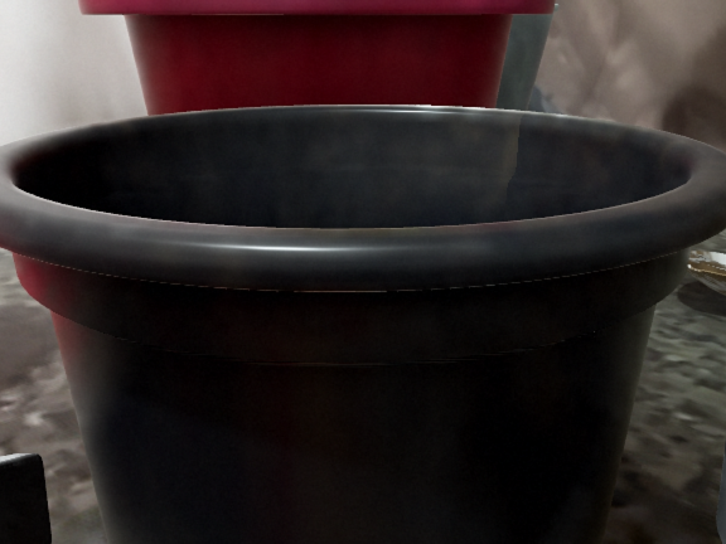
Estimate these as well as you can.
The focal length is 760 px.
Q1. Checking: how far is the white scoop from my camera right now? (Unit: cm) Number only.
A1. 27.8

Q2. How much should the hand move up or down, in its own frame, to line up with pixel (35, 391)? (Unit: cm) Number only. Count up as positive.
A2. -3.7

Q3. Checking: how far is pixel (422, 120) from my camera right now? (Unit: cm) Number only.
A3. 14.2

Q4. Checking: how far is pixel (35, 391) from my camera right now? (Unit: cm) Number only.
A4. 22.5

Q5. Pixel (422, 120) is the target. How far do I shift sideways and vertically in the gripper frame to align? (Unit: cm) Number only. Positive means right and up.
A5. 0.8, 4.5

